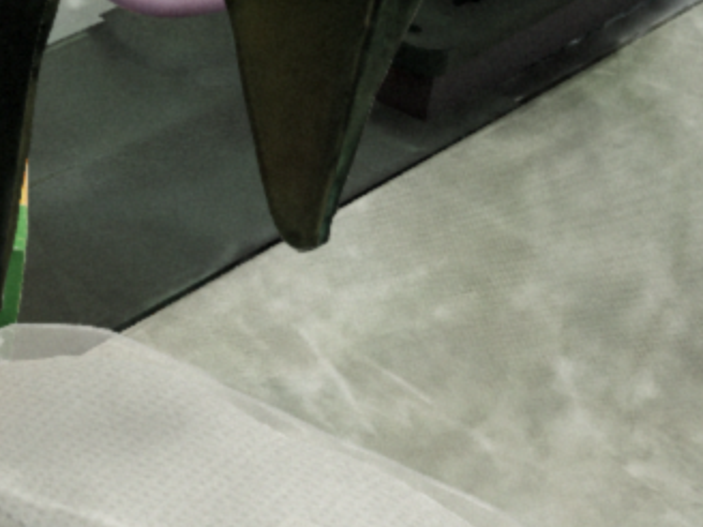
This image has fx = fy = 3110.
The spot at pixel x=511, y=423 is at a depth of 85 cm.
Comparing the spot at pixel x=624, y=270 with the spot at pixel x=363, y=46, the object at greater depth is the spot at pixel x=624, y=270.
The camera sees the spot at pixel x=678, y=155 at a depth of 101 cm.
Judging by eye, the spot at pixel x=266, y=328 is 87 cm from the camera.
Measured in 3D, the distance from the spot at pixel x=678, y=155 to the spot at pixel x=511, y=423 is 19 cm.
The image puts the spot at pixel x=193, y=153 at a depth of 95 cm.
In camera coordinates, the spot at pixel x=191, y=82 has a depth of 99 cm.
